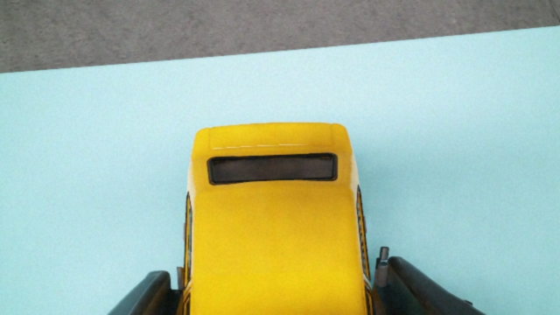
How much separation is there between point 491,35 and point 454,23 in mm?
144

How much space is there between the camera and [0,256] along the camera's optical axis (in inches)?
7.11

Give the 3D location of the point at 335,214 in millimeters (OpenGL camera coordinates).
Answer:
(12, -12, -119)

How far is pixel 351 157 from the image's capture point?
5.44 inches

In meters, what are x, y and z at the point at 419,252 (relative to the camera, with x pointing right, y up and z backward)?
(0.046, -0.031, -0.181)

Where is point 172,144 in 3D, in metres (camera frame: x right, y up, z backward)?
(-0.039, 0.005, -0.199)

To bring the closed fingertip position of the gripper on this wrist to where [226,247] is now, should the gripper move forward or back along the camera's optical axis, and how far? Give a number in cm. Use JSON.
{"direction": "back", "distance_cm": 2.0}

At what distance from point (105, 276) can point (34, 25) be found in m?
0.24

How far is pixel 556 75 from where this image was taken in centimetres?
21.2

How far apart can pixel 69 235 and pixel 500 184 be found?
0.15 m

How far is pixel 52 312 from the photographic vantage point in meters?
0.17

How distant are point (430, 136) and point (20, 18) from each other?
0.29m

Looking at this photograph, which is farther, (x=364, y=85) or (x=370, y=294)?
(x=364, y=85)

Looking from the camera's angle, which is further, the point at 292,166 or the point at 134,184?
the point at 134,184

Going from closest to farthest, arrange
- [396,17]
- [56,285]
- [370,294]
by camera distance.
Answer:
1. [370,294]
2. [56,285]
3. [396,17]

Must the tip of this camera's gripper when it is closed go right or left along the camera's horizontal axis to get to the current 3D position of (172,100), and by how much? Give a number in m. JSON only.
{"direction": "left", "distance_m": 0.040}

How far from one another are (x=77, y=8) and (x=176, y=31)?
70 millimetres

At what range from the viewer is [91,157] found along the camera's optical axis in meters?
0.20

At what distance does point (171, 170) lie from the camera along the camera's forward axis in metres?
0.19

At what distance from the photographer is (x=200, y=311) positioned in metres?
0.11

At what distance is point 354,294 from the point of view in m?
0.11

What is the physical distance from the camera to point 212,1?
0.36 meters

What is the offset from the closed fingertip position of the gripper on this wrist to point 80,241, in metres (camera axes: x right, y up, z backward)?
(-0.066, 0.005, -0.048)

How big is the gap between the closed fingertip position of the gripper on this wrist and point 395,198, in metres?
0.07

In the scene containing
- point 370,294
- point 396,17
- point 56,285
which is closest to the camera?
point 370,294

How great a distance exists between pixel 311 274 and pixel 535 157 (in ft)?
0.40

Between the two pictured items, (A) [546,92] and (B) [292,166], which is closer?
(B) [292,166]
